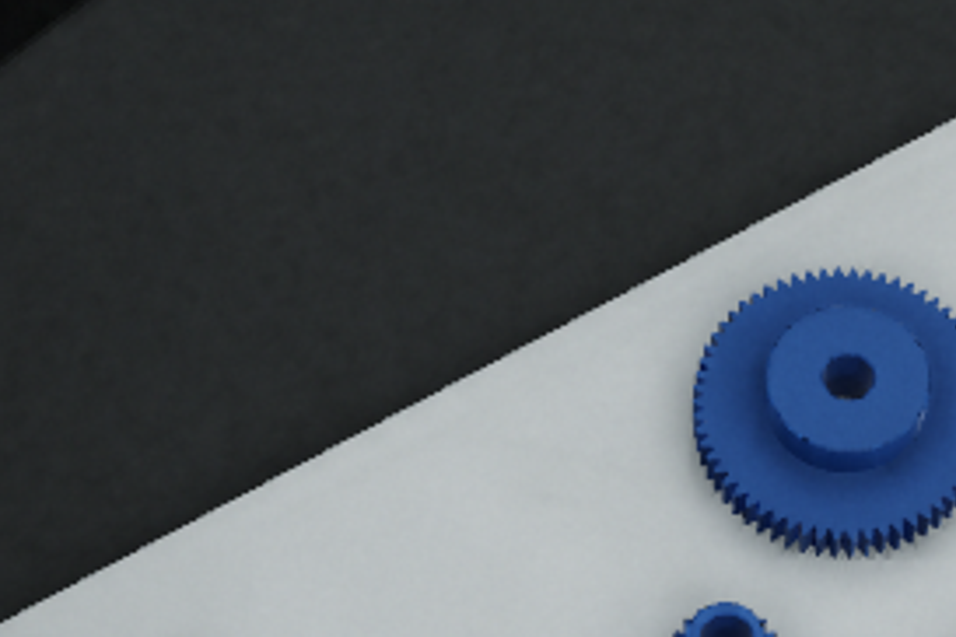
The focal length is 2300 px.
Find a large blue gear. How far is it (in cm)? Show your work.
Location: (803, 376)
Edge pixels: (810, 545), (877, 276)
Apparent span = sqrt((877 - 810)**2 + (545 - 276)**2) = 277 px
Real span ~ 6.1 cm
Distance from the camera = focal length * real span / apparent span = 2300 * 6.1 / 277 = 50.6 cm
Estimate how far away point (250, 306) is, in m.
0.494
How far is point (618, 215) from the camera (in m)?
0.509
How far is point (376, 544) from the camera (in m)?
0.464
